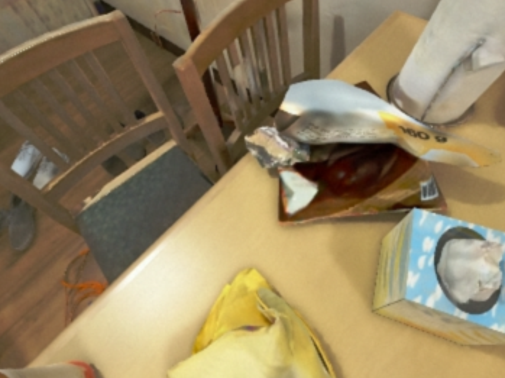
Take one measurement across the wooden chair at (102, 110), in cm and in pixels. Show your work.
Real size ≈ 47.7 cm
Opposite edges: (16, 194), (150, 65)
Size in the image = √((150 - 16)² + (194 - 65)²) = 186 px
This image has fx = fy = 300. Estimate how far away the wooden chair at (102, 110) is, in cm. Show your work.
Distance = focal length × real size / size in the image = 300 × 47.7 / 186 = 76.9 cm
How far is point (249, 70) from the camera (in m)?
0.788
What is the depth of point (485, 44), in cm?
42.0
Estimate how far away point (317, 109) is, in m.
0.470
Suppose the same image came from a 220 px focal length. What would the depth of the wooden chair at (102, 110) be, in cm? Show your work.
Distance = focal length × real size / size in the image = 220 × 47.7 / 186 = 56.4 cm
